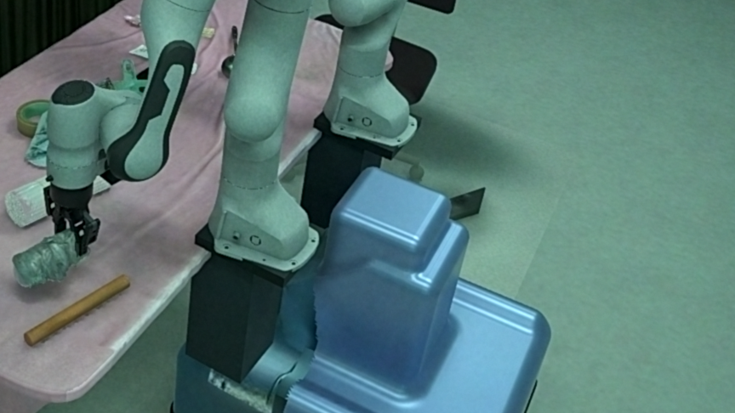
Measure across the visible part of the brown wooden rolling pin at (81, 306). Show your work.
Actual size ≈ 21.9 cm
Endpoints: (25, 341), (128, 279)
Size in the image = √((128 − 25)² + (341 − 279)²) = 120 px
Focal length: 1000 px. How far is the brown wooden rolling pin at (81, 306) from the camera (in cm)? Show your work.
Distance = focal length × actual size ÷ size in the image = 1000 × 21.9 ÷ 120 = 182.5 cm
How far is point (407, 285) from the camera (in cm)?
201.5
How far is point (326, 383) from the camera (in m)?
2.154
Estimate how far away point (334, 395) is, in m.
2.125
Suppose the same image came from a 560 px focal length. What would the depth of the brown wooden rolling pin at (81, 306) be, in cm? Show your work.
Distance = focal length × actual size ÷ size in the image = 560 × 21.9 ÷ 120 = 102.2 cm
